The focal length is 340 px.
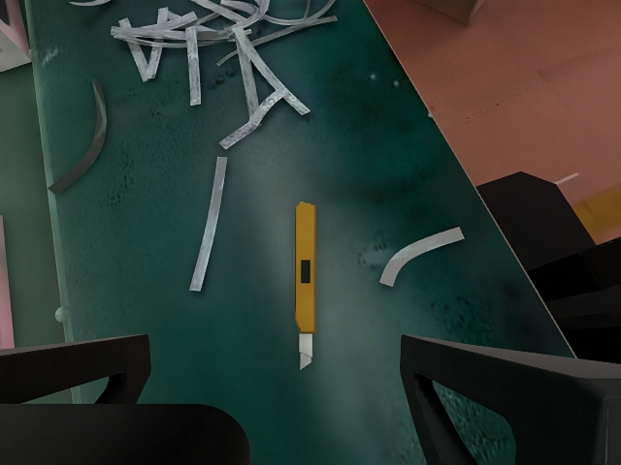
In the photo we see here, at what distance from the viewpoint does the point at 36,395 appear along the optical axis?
0.230ft

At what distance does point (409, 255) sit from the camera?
270mm

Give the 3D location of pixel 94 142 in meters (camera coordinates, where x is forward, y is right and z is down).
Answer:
(0.304, -0.195, -0.081)

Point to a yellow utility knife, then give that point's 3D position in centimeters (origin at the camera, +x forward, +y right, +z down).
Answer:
[304, 285], at (25.4, -0.5, 4.0)

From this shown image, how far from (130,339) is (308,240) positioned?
17.3 cm

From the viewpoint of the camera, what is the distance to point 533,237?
31.11 inches

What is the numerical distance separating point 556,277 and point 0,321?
613 mm

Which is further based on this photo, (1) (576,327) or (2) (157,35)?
(1) (576,327)

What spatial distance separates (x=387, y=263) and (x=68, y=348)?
8.78 inches

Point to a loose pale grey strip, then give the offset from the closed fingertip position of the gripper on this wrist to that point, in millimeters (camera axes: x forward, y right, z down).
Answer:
[202, 266], offset (151, -74, -14)

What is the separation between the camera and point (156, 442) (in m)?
0.033

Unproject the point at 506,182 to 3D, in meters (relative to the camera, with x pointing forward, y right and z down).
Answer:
(0.838, 0.489, -0.124)

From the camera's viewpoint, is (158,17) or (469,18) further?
(469,18)

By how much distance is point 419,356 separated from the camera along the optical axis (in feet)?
0.316

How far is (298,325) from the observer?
24.6cm

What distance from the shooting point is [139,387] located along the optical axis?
10.9cm

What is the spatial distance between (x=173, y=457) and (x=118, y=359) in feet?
0.266

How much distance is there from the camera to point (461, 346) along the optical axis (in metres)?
0.078

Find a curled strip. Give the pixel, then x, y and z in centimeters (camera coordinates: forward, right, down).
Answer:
(100, 97), at (32.2, -20.1, -13.0)

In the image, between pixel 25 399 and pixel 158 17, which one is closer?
pixel 25 399
